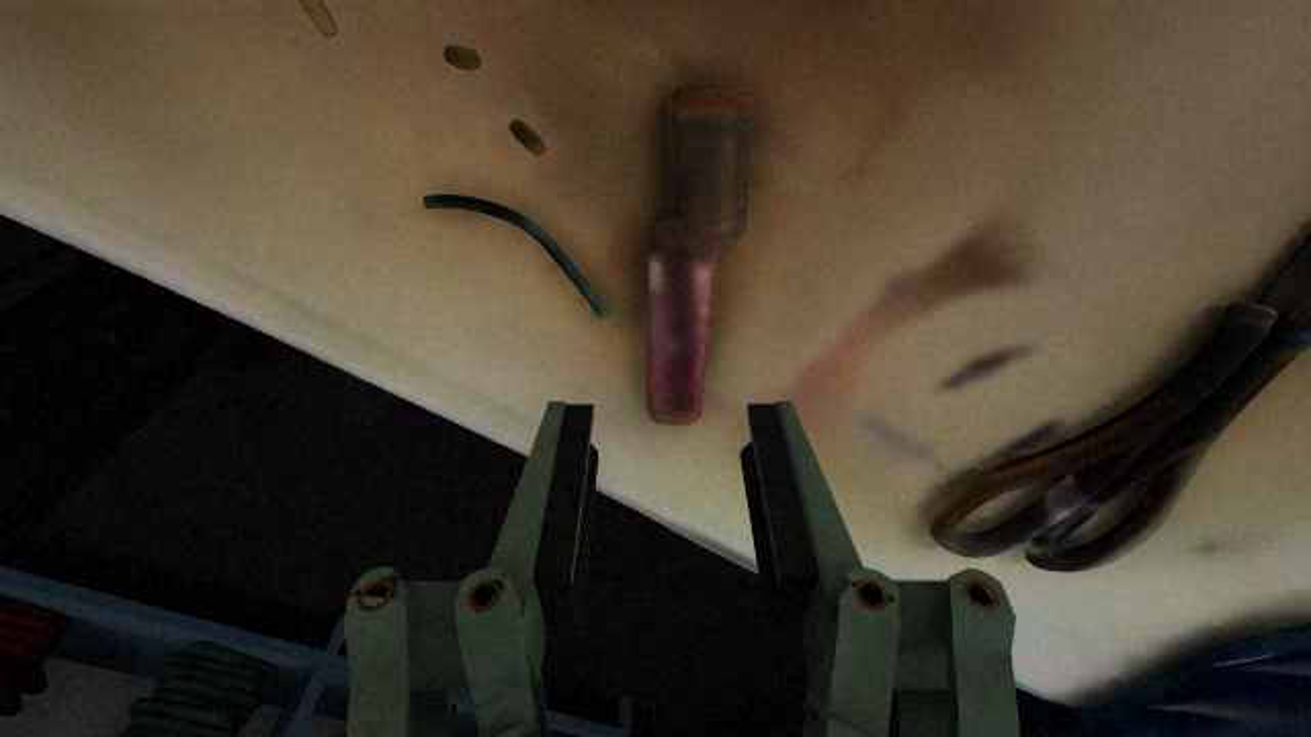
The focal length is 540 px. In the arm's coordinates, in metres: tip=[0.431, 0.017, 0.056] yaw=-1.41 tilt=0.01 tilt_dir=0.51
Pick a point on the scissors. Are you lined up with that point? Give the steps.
Scissors: pixel (1236, 349)
Going straight down, the gripper lands at: (668, 387)
Gap right in the image ≈ 0.162 m
Gap up in the image ≈ 0.016 m
Image right, in the arm's axes = (cos(yaw), sin(yaw)) = (cos(-1.41), sin(-1.41)) = (0.160, -0.987)
Image up, in the arm's axes = (-sin(yaw), cos(yaw)) = (0.987, 0.160)
Move = gap right * image right + gap up * image up = 0.162 * (0.160, -0.987) + 0.016 * (0.987, 0.160) = (0.042, -0.157) m
New position = tip + move = (0.431, 0.017) + (0.042, -0.157) = (0.473, -0.140) m
Distance to move = sqrt(0.042^2 + (-0.157)^2) = 0.163 m
Lined up (within 0.02 m)? 0.163 >= 0.02, so no
